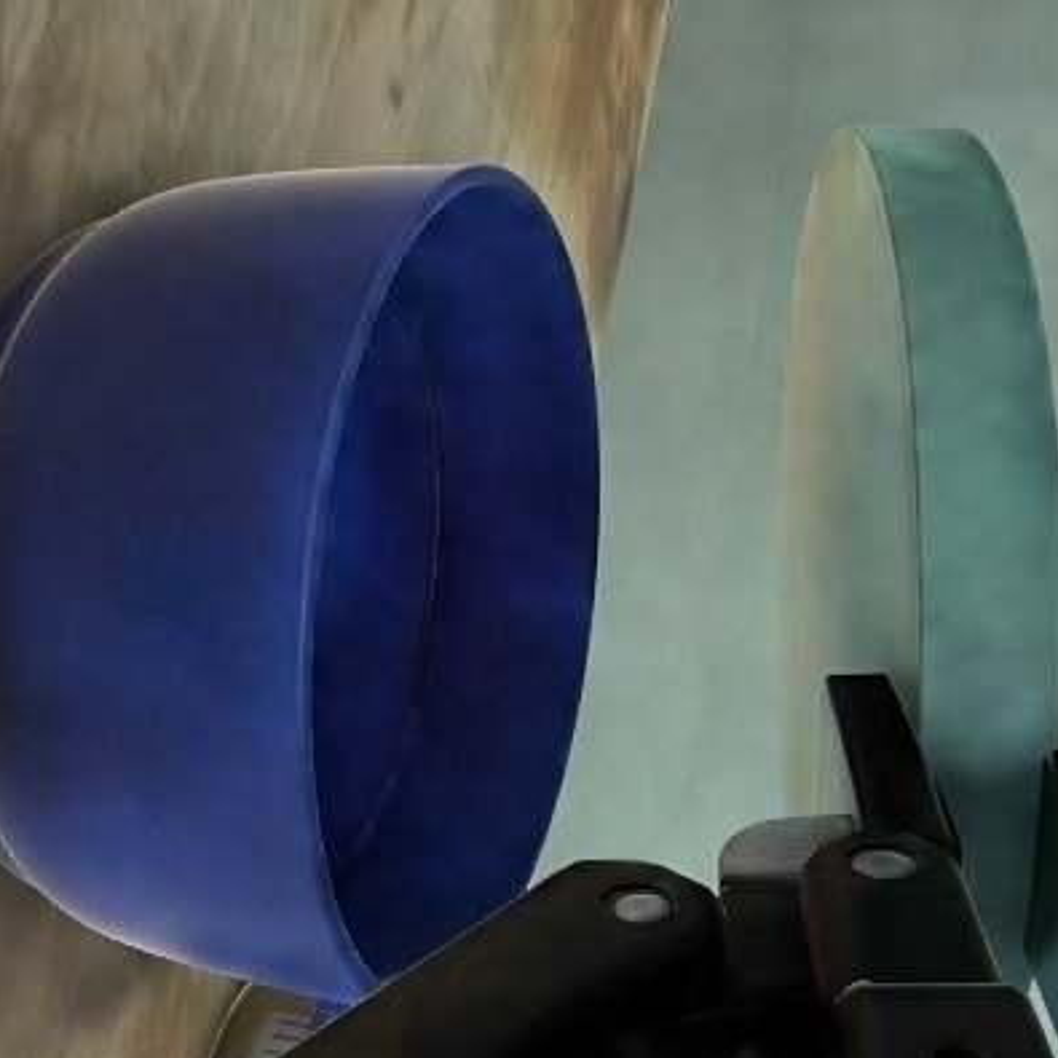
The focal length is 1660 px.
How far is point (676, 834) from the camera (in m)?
0.40
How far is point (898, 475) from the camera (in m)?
0.16
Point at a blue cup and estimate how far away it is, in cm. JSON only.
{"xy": [322, 708], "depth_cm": 26.5}
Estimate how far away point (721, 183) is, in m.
0.47
